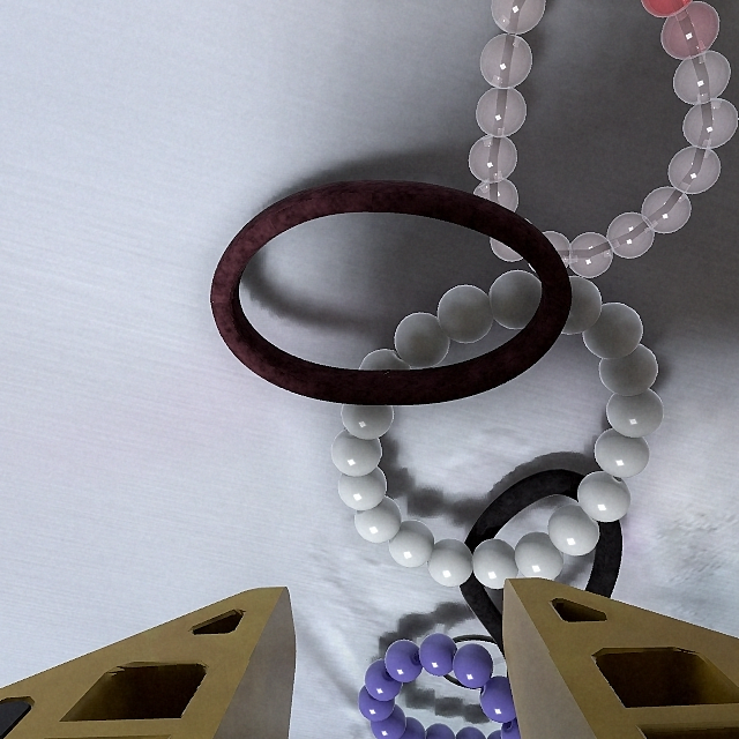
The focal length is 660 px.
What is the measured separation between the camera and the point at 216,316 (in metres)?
0.112

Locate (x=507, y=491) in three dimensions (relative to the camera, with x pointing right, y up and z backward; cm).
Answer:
(3.0, -2.6, -14.2)

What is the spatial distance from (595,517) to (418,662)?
65 millimetres

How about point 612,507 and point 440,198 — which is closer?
point 440,198

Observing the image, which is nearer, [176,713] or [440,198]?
[176,713]

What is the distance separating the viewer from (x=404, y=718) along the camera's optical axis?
18.1cm

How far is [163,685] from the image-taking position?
0.072 m

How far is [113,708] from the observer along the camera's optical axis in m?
0.071

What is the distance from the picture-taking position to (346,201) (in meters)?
0.101

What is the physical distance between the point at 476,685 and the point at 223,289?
0.111 metres

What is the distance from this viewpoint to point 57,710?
0.063 metres

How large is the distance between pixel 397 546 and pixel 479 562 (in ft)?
0.057

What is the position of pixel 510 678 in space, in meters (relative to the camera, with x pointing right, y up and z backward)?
(0.020, -0.043, -0.092)

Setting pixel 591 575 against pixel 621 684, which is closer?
pixel 621 684

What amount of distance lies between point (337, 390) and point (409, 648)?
0.287 ft

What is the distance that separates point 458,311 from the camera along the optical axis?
0.112m

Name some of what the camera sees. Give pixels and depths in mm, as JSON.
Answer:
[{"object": "translucent beaded bracelet", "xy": [680, 36], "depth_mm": 93}, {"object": "maroon hair band", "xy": [233, 316], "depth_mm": 113}, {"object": "white beaded bracelet", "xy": [597, 495], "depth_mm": 129}, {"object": "black hair tie", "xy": [529, 486], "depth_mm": 139}]

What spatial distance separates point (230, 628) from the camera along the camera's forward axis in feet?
0.273
